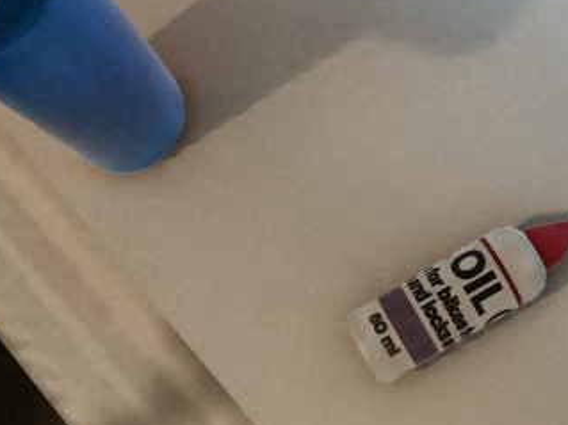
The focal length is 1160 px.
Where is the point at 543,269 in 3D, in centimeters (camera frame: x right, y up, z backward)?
(13.4, -2.9, -59.6)

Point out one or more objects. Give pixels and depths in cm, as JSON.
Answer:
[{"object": "small white bottle", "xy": [417, 306], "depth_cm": 59.0}]

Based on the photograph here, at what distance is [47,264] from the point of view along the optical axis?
32.89 inches

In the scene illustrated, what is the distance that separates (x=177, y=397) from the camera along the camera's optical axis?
80.0cm

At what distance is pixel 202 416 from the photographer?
794mm

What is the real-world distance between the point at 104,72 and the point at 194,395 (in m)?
0.32

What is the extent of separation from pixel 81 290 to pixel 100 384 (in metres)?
0.07

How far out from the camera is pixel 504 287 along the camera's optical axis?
587mm

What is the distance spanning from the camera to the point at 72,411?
2.658 feet

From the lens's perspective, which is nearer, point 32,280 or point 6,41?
point 6,41

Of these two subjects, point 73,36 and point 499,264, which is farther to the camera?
point 499,264

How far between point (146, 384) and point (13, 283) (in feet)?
0.40

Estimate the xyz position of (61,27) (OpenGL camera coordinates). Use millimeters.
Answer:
(-91, 76, -478)

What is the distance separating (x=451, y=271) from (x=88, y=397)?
32.3cm

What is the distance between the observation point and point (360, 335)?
593 mm

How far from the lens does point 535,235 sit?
59.7 centimetres

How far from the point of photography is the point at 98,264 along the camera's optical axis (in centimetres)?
82.9
